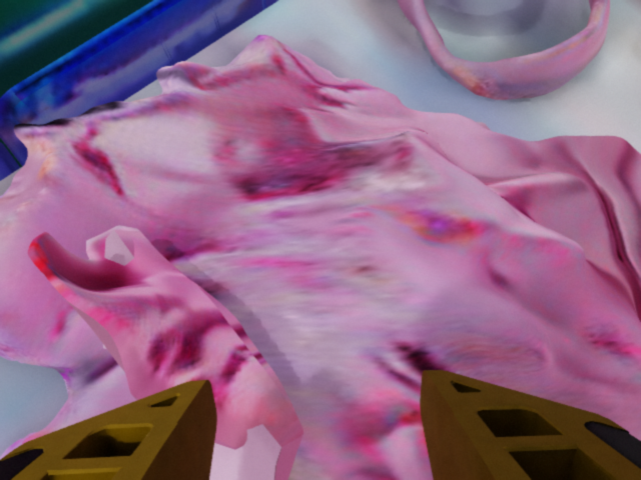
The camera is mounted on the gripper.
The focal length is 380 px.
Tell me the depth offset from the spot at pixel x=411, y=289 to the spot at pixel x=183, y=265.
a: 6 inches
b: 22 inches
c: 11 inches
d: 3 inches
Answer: d
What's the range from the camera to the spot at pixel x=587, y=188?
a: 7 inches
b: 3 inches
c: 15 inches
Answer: a
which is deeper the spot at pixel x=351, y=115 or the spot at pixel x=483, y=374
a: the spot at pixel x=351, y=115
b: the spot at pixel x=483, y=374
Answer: a
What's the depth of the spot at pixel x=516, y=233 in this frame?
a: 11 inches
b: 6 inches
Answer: b
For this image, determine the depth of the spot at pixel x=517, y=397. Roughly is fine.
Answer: 3 inches.
